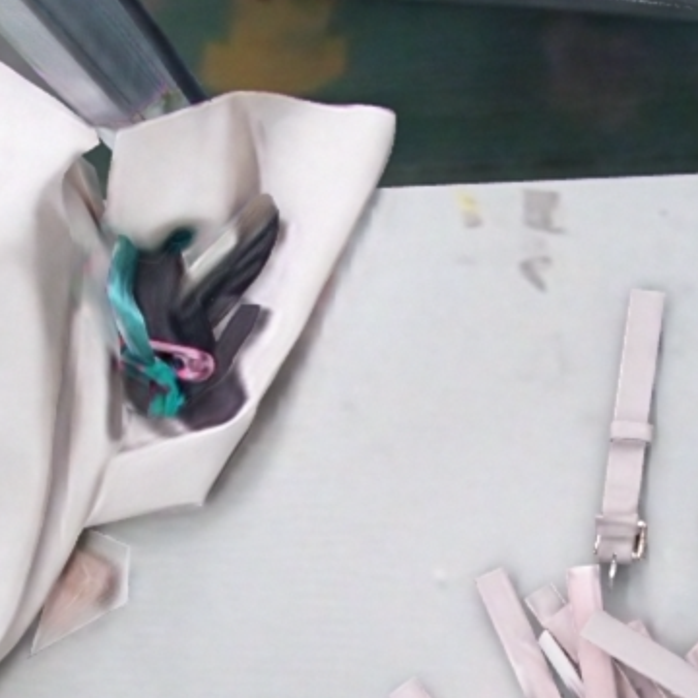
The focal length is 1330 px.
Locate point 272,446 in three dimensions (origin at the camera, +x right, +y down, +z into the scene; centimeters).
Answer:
(-4.6, 5.9, 79.7)

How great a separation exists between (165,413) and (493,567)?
217 millimetres

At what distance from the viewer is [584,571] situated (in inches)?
26.72

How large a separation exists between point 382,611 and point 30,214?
29.9 cm

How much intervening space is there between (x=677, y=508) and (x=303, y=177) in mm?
310

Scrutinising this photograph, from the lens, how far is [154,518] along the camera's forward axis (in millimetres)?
806

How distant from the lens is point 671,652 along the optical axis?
0.650 metres

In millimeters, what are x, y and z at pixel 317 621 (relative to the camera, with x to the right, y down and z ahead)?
(-18, 156, 750)

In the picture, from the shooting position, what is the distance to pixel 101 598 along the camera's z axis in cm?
79.6

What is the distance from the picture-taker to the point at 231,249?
823 millimetres

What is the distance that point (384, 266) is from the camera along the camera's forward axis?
813 mm

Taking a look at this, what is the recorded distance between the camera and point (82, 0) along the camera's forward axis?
28.74 inches

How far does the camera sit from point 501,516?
2.415ft

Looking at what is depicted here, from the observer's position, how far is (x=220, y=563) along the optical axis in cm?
78.2

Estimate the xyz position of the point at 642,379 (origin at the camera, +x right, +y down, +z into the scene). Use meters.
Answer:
(0.162, 0.017, 0.729)
